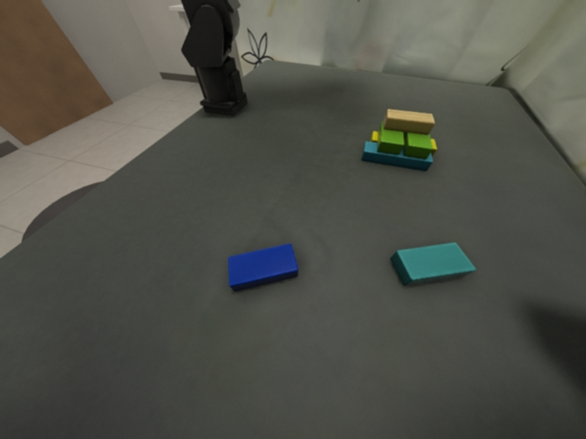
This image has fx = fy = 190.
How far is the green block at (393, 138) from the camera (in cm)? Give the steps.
True size ~ 3.2 cm
Edges: (377, 136), (403, 140)
Size in the image = sqrt((403 - 377)**2 + (140 - 136)**2) = 26 px
Depth = focal length * true size / size in the image = 190 * 3.2 / 26 = 23.4 cm
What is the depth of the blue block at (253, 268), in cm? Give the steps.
True size ~ 5.5 cm
Edges: (228, 275), (295, 258)
Size in the image = sqrt((295 - 228)**2 + (275 - 258)**2) = 69 px
Depth = focal length * true size / size in the image = 190 * 5.5 / 69 = 15.1 cm
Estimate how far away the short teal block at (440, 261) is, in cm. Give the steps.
True size ~ 5.8 cm
Edges: (395, 269), (467, 257)
Size in the image = sqrt((467 - 395)**2 + (269 - 257)**2) = 73 px
Depth = focal length * true size / size in the image = 190 * 5.8 / 73 = 15.1 cm
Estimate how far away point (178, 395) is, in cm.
11.9
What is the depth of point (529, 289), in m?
0.156
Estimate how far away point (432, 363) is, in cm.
12.7
